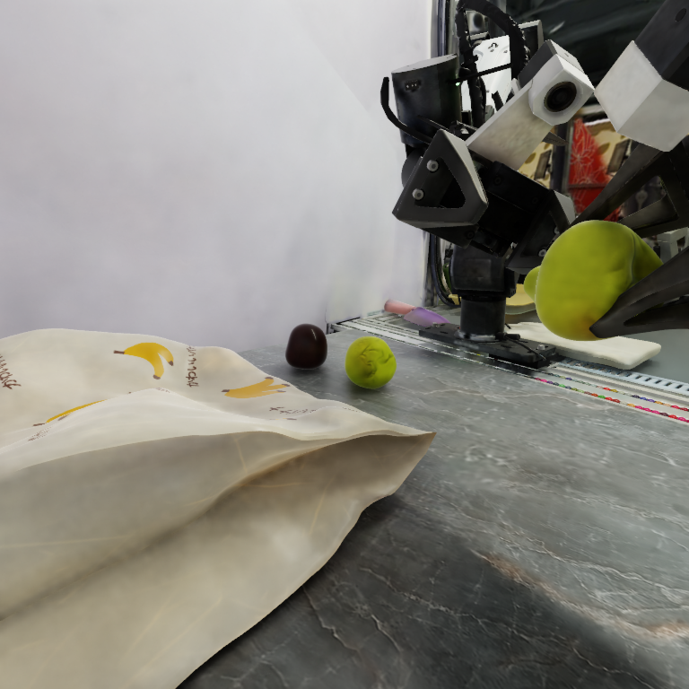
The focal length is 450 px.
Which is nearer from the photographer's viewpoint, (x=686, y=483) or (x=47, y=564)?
(x=47, y=564)

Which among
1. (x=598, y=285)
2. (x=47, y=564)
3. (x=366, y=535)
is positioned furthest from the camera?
(x=366, y=535)

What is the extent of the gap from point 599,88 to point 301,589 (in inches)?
11.04

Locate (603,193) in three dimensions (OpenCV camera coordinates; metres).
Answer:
(0.145, -0.085, 0.255)

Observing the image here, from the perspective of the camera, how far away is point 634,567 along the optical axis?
0.861 feet

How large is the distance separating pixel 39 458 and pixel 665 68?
0.275 metres

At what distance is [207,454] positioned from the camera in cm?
22.5

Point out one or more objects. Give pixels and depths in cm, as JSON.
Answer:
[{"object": "purple scoop", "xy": [411, 311], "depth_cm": 88.6}, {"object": "green pear", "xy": [562, 275], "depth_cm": 24.3}, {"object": "dark purple mangosteen", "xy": [309, 356], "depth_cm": 59.7}]

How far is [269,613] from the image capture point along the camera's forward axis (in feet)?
0.778

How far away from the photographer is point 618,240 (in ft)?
0.777

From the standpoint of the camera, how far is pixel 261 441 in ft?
0.789

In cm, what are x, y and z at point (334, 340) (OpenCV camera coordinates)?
(-1.7, -0.7, 76.7)

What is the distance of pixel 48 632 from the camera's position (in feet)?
0.638

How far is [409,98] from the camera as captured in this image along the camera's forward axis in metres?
0.387

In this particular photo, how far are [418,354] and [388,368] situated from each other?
6.39 inches

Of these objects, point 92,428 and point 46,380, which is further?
point 46,380

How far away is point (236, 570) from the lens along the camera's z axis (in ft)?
0.787

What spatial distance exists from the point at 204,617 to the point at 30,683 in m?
0.069
